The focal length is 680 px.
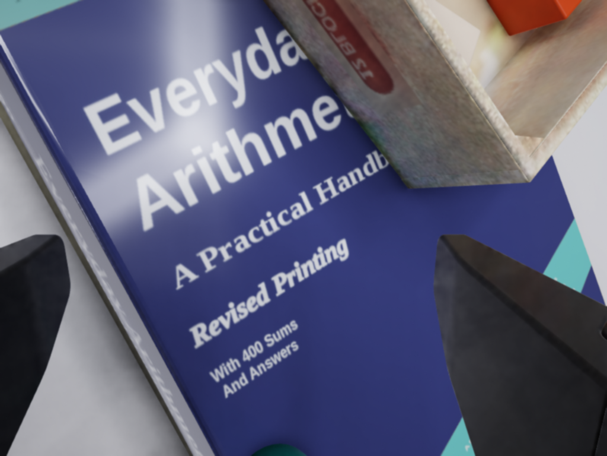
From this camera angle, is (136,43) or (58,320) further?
(136,43)

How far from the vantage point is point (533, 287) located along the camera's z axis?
82 mm

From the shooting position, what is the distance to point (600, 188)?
0.37 m

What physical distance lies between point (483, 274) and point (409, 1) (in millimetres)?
111

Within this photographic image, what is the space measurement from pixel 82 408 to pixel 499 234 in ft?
0.56

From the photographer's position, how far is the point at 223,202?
0.22 meters

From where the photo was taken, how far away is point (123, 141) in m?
0.20

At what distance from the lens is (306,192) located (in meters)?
0.23

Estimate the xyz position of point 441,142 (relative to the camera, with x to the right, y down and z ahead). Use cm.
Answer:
(4.3, -2.7, 21.5)

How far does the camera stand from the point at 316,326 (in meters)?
0.24

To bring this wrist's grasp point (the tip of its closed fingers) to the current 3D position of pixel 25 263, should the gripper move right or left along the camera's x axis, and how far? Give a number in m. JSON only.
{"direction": "left", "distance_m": 0.030}

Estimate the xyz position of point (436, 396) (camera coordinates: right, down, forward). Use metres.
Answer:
(0.051, 0.065, 0.263)

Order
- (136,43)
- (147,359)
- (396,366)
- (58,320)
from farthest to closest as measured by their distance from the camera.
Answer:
(396,366) > (147,359) > (136,43) > (58,320)

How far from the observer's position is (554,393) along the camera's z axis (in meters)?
0.07

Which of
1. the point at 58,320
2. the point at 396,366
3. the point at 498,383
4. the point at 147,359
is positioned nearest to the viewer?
the point at 498,383

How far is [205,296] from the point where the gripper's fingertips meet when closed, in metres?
0.11

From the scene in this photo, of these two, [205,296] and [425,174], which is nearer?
[205,296]

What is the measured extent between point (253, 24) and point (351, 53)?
3.4 centimetres

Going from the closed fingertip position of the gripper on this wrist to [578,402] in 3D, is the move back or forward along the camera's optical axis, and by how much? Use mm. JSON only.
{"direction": "back", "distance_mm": 47}

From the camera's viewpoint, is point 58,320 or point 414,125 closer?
point 58,320

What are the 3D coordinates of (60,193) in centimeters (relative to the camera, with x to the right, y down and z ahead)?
(-7.4, -1.1, 20.7)

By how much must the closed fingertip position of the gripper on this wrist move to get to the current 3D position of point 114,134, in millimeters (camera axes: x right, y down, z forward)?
(-47, -34, 90)

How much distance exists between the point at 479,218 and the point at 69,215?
154 mm

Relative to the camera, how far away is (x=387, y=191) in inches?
9.76

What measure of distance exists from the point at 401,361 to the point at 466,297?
169 millimetres

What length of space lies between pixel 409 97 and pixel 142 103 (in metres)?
0.08

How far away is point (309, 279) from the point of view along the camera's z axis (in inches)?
9.20
